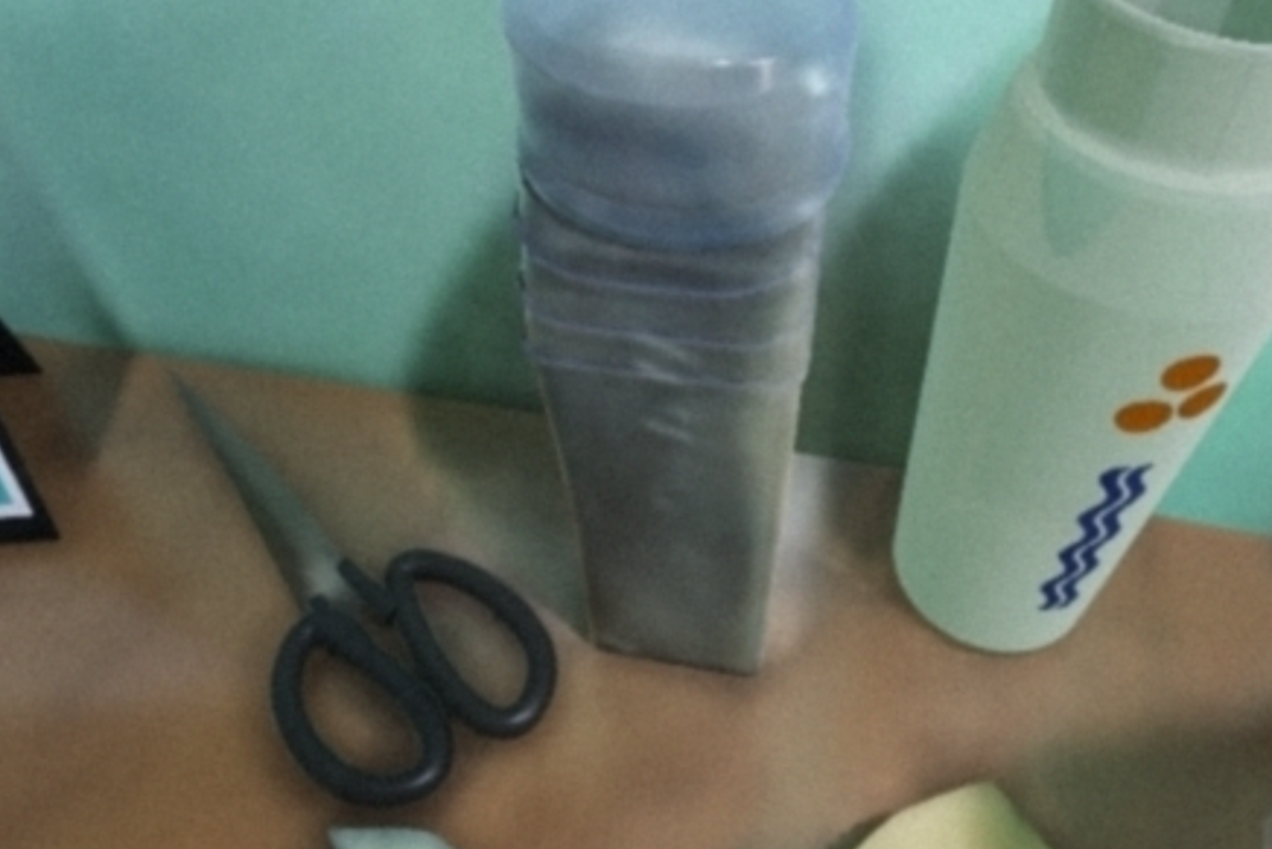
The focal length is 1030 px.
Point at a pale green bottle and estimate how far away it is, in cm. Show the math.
Pixel: (1010, 421)
Opposite edges: (934, 332), (1221, 408)
Span in the image = sqrt((1221 - 934)^2 + (408 - 332)^2) = 297 px
True span ≈ 6.7 cm
Distance = focal length * true span / span in the image = 1030 * 6.7 / 297 = 23.2 cm
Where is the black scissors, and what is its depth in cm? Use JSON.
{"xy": [313, 582], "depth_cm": 32.3}
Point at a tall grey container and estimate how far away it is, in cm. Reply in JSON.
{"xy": [649, 366], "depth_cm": 21.7}
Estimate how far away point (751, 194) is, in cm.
19.0
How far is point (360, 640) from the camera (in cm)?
30.6
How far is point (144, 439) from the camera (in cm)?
36.8
